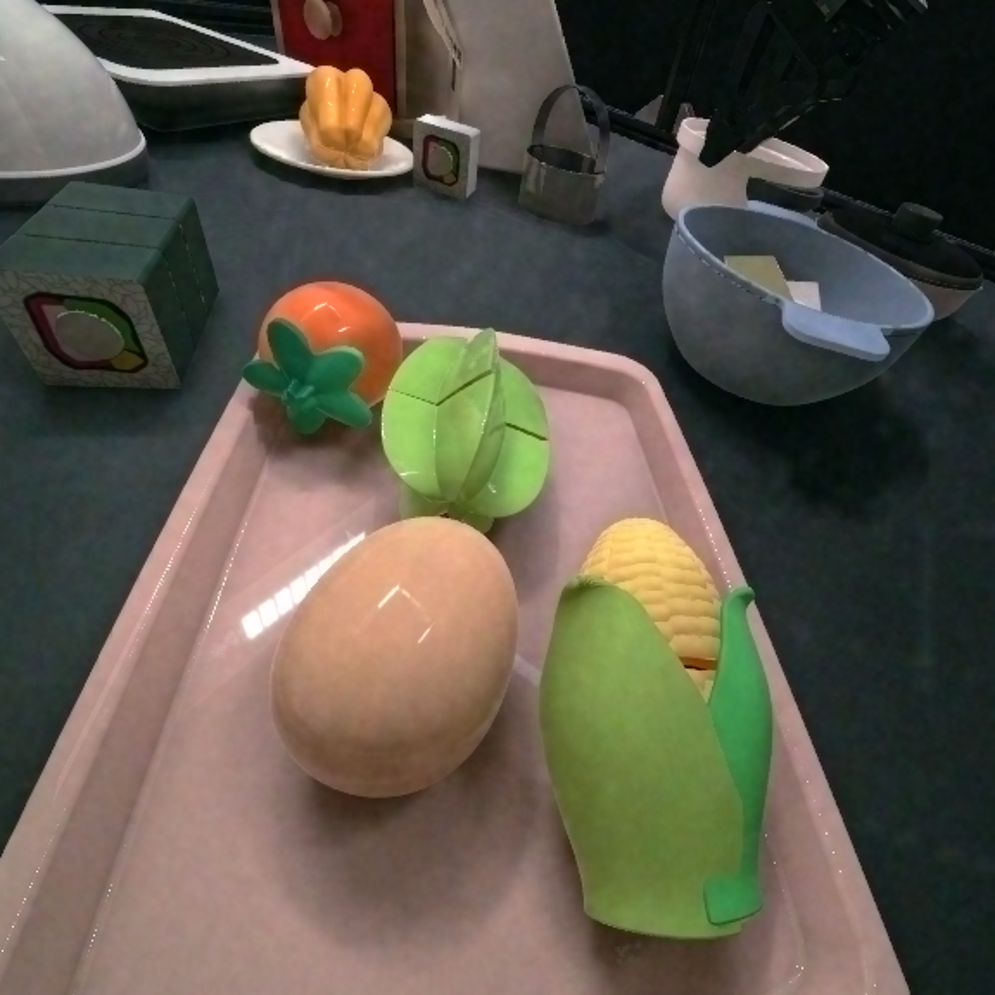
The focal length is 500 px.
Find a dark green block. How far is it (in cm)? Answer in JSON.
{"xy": [40, 299], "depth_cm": 13.9}
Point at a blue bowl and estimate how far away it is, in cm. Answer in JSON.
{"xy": [757, 358], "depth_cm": 20.4}
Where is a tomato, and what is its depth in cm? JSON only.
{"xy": [329, 323], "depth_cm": 14.3}
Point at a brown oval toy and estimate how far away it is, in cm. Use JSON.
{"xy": [353, 705], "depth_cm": 7.5}
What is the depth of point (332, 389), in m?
0.146
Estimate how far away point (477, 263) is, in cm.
27.8
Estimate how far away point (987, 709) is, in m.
0.147
